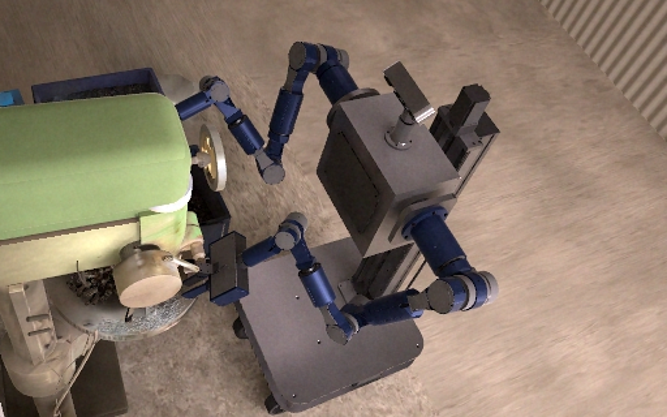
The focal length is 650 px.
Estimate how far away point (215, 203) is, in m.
2.037
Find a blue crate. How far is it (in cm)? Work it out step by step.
Pixel: (130, 77)
Edge pixels: (31, 89), (158, 81)
Apparent size = √((158 - 31)² + (89 - 81)²) = 127 px
Actual size ≈ 41.4 cm
Distance from the camera = focal length · actual size / apparent size = 650 · 41.4 / 127 = 211.9 cm
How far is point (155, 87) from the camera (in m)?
2.322
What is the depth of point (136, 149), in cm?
99.2
